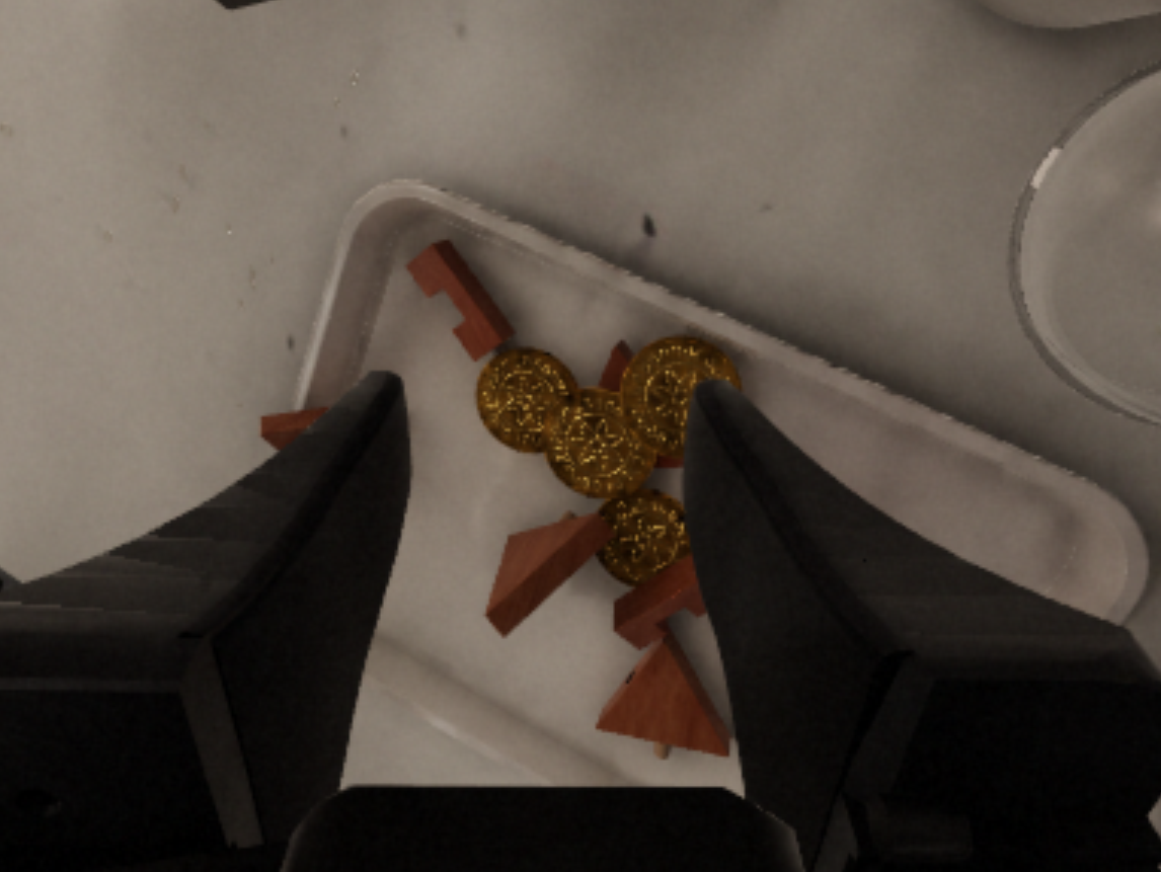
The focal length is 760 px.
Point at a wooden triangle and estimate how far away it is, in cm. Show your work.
Location: (542, 566)
Edge pixels: (486, 606), (582, 516)
Apparent span = √((582 - 486)² + (606 - 516)²) = 132 px
Physical span ≈ 3.7 cm
Distance = focal length · physical span / apparent span = 760 · 3.7 / 132 = 21.3 cm
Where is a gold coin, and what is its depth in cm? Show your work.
Location: (594, 469)
Edge pixels: (565, 398), (623, 495)
Apparent span = √((623 - 565)² + (495 - 398)²) = 113 px
Physical span ≈ 3.4 cm
Distance = focal length · physical span / apparent span = 760 · 3.4 / 113 = 22.9 cm
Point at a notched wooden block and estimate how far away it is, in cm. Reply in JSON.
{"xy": [645, 615], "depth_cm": 23.0}
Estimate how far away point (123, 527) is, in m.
0.313
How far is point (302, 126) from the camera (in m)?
0.245
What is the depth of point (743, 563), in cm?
9.5
